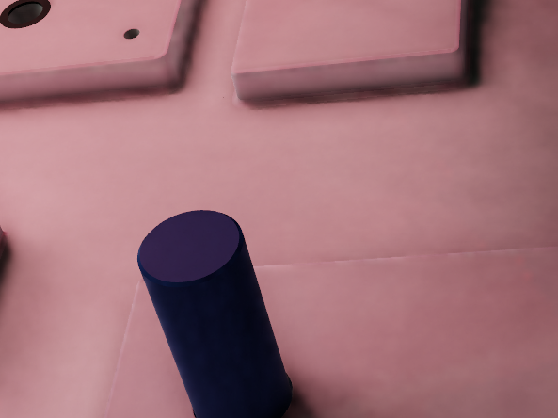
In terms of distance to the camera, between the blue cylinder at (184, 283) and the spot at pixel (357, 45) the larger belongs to the spot at pixel (357, 45).
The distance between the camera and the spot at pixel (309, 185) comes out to 30.2 cm.
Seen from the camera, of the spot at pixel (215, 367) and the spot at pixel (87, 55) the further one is the spot at pixel (87, 55).
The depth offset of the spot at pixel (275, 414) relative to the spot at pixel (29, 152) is -9.0 cm.
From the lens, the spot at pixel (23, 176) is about 32.3 cm away.
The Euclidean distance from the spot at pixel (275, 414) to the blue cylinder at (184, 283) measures 3.5 cm.
